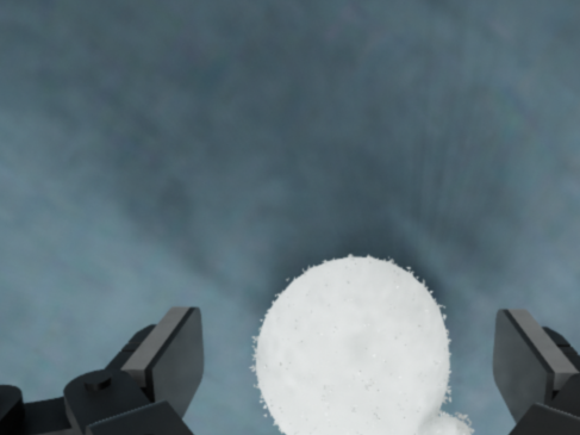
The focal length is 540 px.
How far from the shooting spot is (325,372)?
0.133 meters

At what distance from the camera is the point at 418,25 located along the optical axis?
0.161 metres

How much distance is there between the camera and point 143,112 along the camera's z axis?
0.177m

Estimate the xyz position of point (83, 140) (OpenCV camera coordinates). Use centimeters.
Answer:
(-6.6, -2.5, 18.1)

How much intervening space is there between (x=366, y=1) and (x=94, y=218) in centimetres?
11.2

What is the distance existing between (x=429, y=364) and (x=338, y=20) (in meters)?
0.104

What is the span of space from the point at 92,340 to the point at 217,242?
0.191 ft

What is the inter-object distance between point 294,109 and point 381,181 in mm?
36

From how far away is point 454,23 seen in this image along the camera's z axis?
16.0 cm

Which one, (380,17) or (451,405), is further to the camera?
(451,405)

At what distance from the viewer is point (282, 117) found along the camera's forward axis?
6.76 inches

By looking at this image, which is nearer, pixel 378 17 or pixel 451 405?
pixel 378 17

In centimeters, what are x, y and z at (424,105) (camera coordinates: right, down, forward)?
(4.2, -3.5, 16.6)

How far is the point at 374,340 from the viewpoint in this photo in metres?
0.132

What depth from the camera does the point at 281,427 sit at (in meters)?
0.150

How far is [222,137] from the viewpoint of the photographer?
0.576 feet
